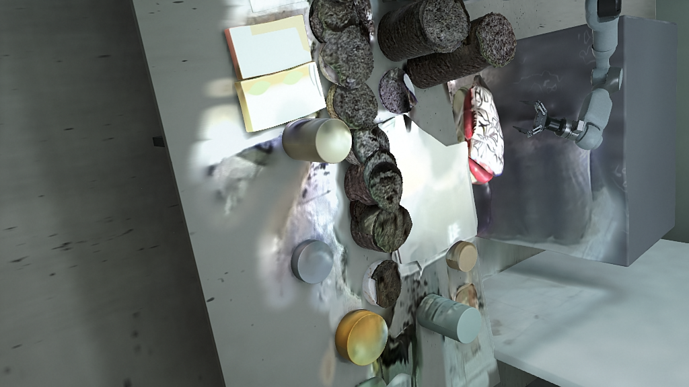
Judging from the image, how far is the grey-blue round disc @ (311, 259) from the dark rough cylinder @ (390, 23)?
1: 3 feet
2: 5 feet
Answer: 1
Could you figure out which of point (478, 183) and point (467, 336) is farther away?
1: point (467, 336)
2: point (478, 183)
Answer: 2
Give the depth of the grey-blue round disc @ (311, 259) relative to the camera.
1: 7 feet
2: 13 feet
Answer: 1
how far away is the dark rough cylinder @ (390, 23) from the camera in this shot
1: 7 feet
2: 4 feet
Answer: 1
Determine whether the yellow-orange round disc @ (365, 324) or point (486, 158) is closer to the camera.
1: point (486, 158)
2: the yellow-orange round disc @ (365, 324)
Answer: 2
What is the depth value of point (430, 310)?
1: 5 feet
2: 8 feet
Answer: 2
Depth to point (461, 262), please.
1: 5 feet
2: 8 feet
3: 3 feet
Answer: 2
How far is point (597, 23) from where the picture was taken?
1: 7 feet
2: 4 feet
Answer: 1
